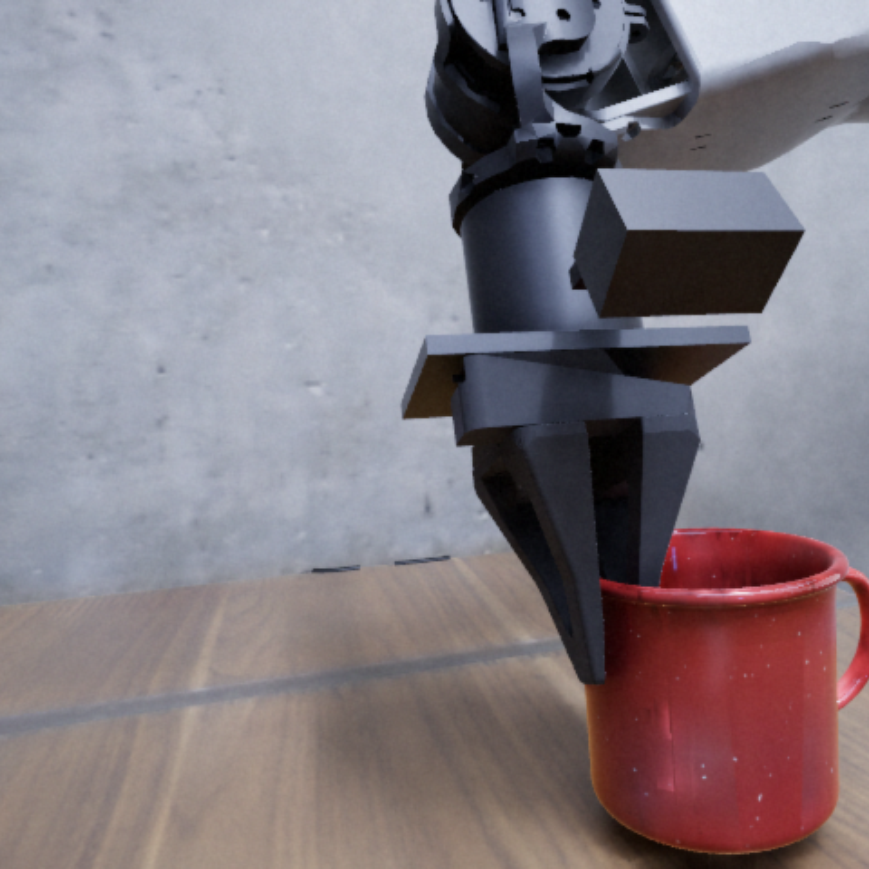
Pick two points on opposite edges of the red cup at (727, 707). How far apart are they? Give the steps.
Real size: about 11.2 cm
Edges: (707, 852), (752, 528)
Size in pixels = sqrt((752 - 707)^2 + (852 - 528)^2) = 327 px
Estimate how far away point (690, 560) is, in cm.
30.1
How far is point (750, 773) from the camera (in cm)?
22.6
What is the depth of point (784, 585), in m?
0.220
